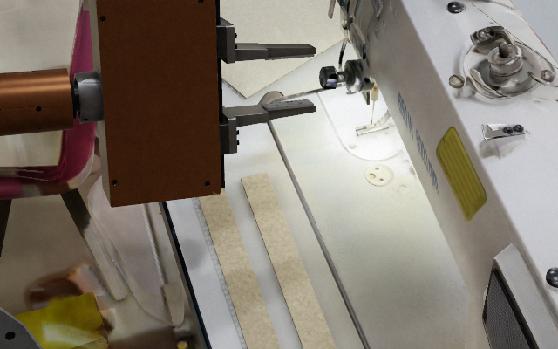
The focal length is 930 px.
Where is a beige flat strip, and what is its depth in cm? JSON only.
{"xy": [297, 293], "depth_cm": 73.2}
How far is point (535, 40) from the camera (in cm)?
60.4
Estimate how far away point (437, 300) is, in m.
0.730
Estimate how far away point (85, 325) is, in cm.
150.1
